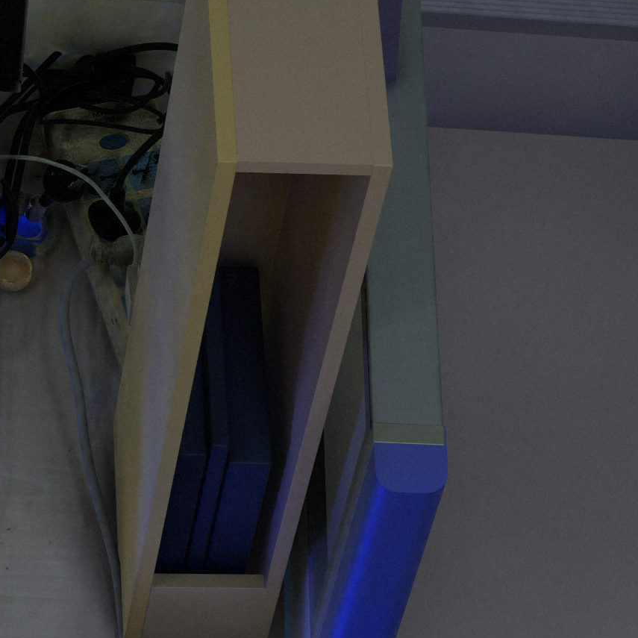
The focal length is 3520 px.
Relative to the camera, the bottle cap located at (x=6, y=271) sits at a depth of 2.74 m.
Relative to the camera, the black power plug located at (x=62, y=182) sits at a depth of 2.73 m.
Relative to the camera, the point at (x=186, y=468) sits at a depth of 2.40 m.
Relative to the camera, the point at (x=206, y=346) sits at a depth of 2.43 m.
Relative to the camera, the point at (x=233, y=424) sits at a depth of 2.42 m.
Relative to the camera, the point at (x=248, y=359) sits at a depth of 2.45 m.
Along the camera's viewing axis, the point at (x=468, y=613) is 2.63 m out.
